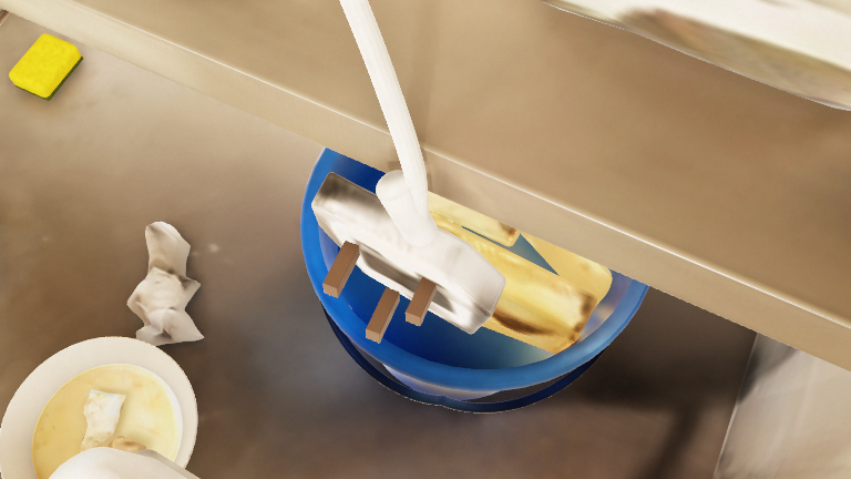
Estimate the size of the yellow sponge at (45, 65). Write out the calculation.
Physical span ≈ 7.4 cm
Endpoints: (26, 90), (66, 41)
Apparent span = √((66 − 26)² + (90 − 41)²) = 63 px
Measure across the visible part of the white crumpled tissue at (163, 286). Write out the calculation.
Physical span ≈ 12.5 cm
Endpoints: (159, 221), (167, 343)
Apparent span = √((167 − 159)² + (343 − 221)²) = 122 px
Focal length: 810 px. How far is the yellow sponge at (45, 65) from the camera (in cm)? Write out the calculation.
Depth = focal length × physical span / apparent span = 810 × 7.4 / 63 = 95.1 cm
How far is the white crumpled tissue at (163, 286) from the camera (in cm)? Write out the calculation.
Depth = focal length × physical span / apparent span = 810 × 12.5 / 122 = 83.0 cm
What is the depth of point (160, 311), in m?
0.80
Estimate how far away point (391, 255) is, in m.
0.28
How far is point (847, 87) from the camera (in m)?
0.24
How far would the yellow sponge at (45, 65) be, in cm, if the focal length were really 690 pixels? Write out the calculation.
Depth = focal length × physical span / apparent span = 690 × 7.4 / 63 = 81.0 cm
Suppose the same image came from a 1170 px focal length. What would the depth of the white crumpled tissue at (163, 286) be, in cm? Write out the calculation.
Depth = focal length × physical span / apparent span = 1170 × 12.5 / 122 = 119.9 cm
